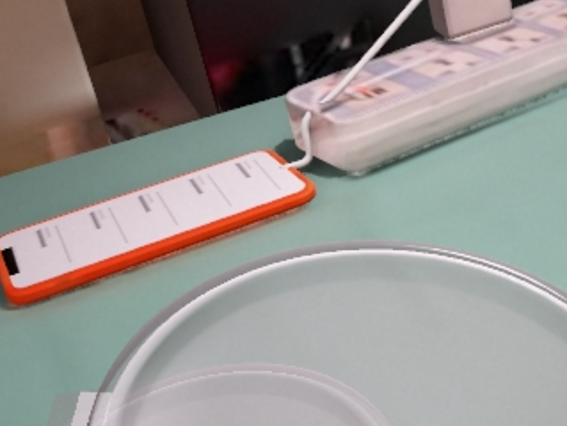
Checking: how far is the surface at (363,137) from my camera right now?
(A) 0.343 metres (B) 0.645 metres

B

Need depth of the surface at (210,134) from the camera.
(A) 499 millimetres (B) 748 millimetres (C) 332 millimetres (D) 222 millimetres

B

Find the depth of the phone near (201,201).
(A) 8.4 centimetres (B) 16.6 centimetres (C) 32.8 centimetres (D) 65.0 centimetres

D

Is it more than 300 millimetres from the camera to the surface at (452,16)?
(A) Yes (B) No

A

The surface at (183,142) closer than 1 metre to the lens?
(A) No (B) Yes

B

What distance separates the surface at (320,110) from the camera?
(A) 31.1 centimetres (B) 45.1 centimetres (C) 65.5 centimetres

C

